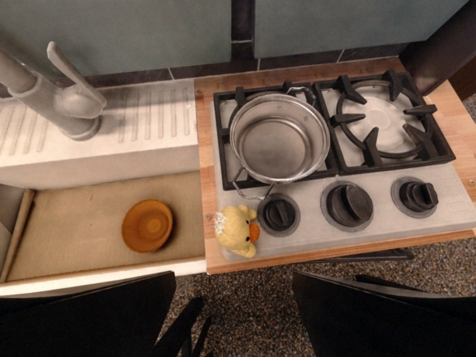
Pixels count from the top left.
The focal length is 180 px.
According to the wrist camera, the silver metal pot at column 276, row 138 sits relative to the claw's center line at 5.4 cm up.
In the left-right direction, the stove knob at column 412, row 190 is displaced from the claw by 19.2 cm right.
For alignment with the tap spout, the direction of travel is left.
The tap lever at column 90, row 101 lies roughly 24.8 cm from the fingertips.
